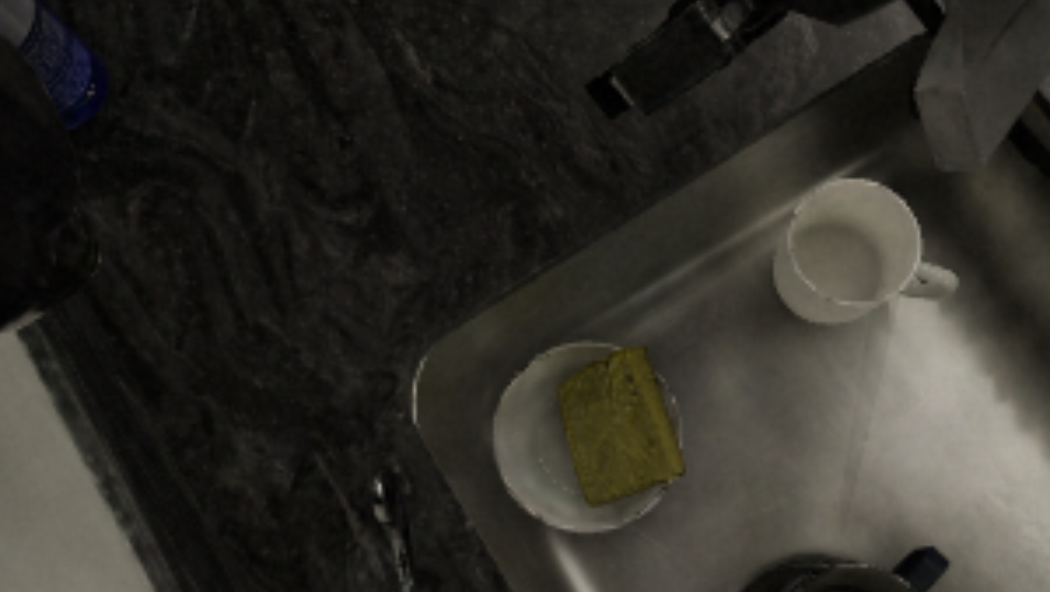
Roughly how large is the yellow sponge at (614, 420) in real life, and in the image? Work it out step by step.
Physical span ≈ 8.6 cm
Opposite edges: (595, 361), (639, 493)
Span in the image = √((639 - 595)² + (493 - 361)²) = 139 px
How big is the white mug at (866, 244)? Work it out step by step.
Physical span ≈ 9.3 cm
Opposite edges: (773, 267), (919, 232)
Span in the image = √((919 - 773)² + (267 - 232)²) = 150 px
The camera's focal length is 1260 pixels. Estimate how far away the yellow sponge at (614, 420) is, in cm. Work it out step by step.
Distance = focal length · physical span / span in the image = 1260 · 8.6 / 139 = 78.0 cm
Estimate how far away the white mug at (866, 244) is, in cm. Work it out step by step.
Distance = focal length · physical span / span in the image = 1260 · 9.3 / 150 = 78.1 cm
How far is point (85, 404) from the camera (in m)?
0.604
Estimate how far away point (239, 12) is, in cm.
75.5
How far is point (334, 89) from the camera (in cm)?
73.8
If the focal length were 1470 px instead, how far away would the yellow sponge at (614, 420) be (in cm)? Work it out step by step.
Distance = focal length · physical span / span in the image = 1470 · 8.6 / 139 = 90.9 cm
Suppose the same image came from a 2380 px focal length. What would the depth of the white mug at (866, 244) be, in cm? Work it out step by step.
Distance = focal length · physical span / span in the image = 2380 · 9.3 / 150 = 147.6 cm
